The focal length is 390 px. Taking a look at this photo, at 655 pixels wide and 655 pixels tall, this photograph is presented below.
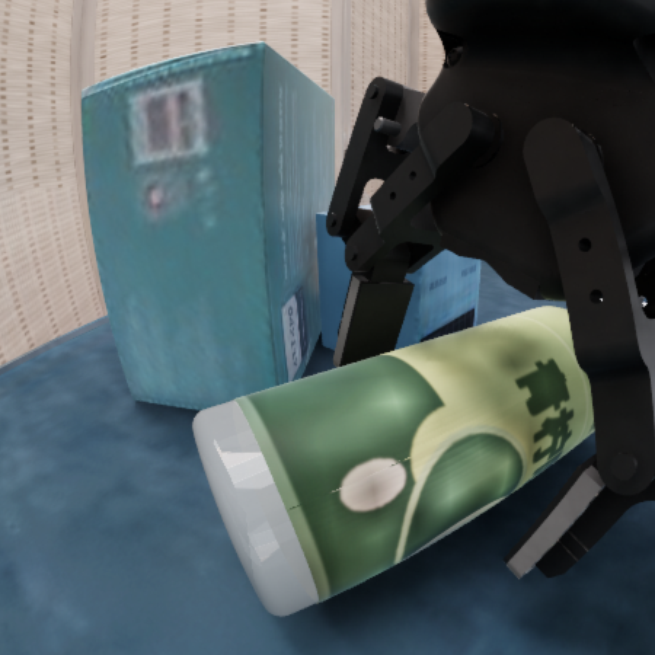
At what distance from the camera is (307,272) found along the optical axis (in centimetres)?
21.9

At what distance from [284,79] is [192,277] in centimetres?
9.4

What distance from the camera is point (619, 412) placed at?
5.2 cm

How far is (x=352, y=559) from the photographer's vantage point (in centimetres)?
7.6

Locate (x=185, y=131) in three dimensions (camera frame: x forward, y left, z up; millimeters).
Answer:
(135, 58, 77)

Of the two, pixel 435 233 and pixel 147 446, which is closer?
pixel 435 233

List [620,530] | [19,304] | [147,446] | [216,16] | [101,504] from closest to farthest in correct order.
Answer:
[620,530]
[101,504]
[147,446]
[19,304]
[216,16]

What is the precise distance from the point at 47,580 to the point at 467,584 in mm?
151

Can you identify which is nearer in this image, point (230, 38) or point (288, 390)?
point (288, 390)

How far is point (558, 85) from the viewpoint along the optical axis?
5.9cm

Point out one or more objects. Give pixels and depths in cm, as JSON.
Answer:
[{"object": "green-labelled bottle", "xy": [453, 446], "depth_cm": 8.8}]

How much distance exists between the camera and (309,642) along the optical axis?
8.5cm

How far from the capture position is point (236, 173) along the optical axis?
0.138 metres

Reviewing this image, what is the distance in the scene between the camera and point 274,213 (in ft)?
0.506

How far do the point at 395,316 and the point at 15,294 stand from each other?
653mm

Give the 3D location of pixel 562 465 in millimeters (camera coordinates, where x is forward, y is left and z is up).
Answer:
(136, -99, -58)

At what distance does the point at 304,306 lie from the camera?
0.216 metres

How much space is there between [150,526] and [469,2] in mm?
180
